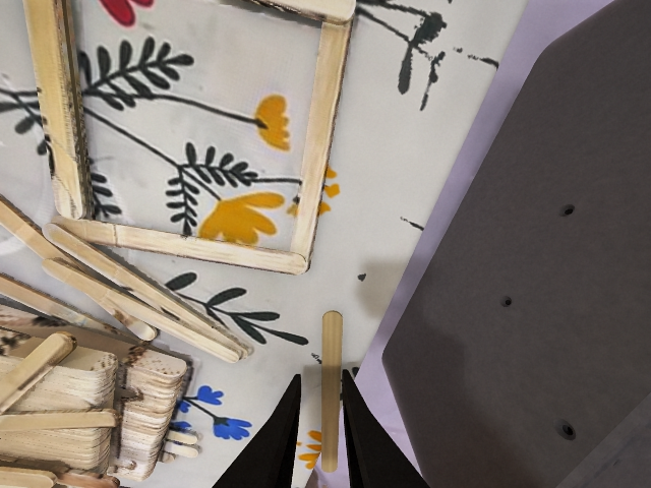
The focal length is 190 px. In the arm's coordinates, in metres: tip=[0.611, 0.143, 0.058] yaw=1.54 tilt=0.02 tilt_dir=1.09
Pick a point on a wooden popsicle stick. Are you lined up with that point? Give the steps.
Wooden popsicle stick: at (332, 327)
Going straight down, the gripper lands at: (321, 367)
Error right in the picture: about 0.006 m
Error up in the picture: about 0.032 m
Picture right, in the arm's axes = (cos(yaw), sin(yaw)) = (cos(1.54), sin(1.54)) = (0.031, 1.000)
Picture up, in the arm's axes = (-sin(yaw), cos(yaw)) = (-1.000, 0.031)
Move = error right * picture right + error up * picture up = 0.006 * (0.031, 1.000) + 0.032 * (-1.000, 0.031) = (-0.032, 0.007) m
Goal = tip + move = (0.611, 0.143) + (-0.032, 0.007) = (0.579, 0.150) m
Length of the move = sqrt((-0.032)^2 + 0.007^2) = 0.033 m
Lined up (within 0.02 m)? 0.033 >= 0.02, so no
